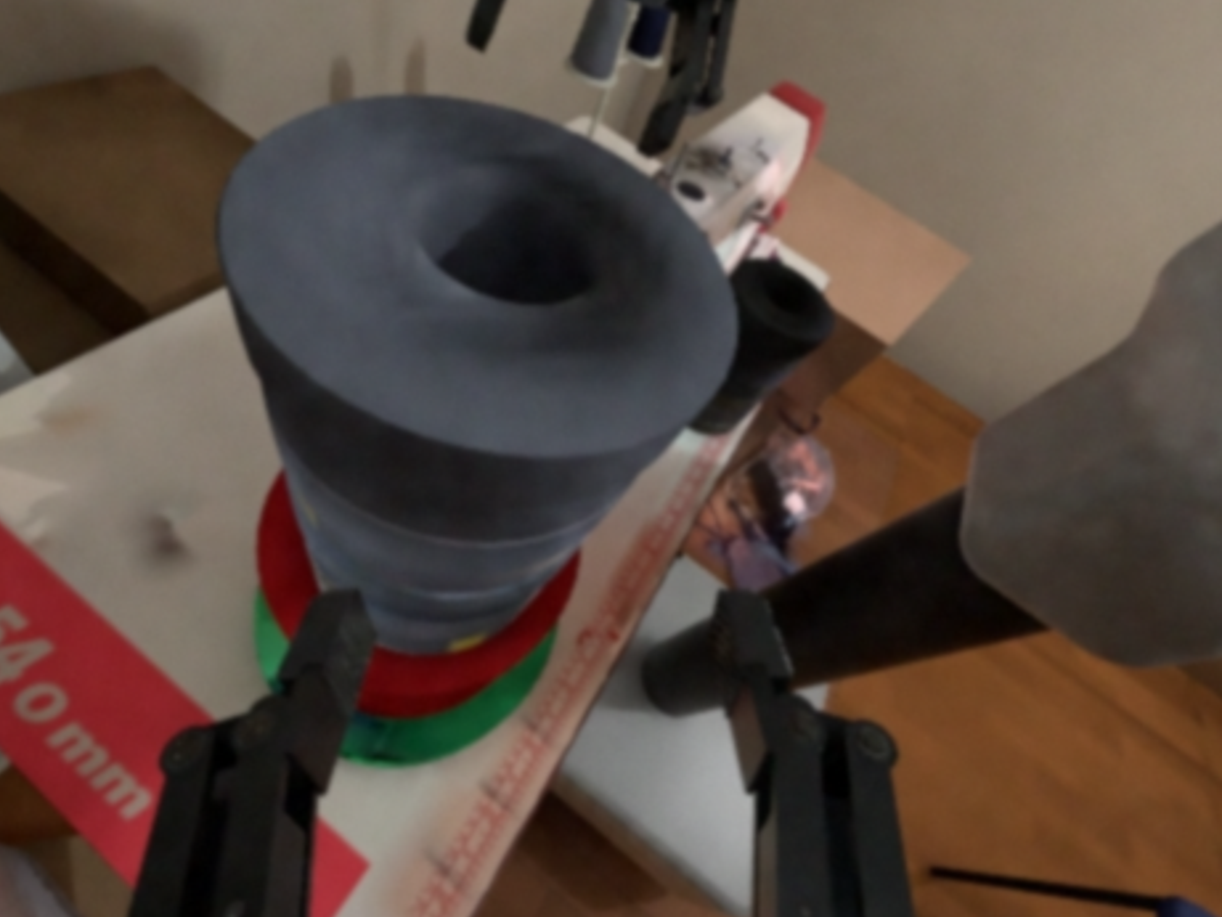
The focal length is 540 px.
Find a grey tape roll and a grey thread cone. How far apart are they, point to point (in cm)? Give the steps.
Grey tape roll: at (406, 255), depth ≈ 12.0 cm
Grey thread cone: at (589, 51), depth ≈ 75.5 cm
Offset across the image ≈ 48.7 cm
Depth offset = 75.5 - 12.0 = 63.5 cm
Straight-line distance = sqrt(offset across the image^2 + depth offset^2) = sqrt(48.7^2 + 63.5^2) = 80.0 cm
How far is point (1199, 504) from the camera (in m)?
0.285
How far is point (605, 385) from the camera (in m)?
0.117
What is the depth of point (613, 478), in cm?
12.3
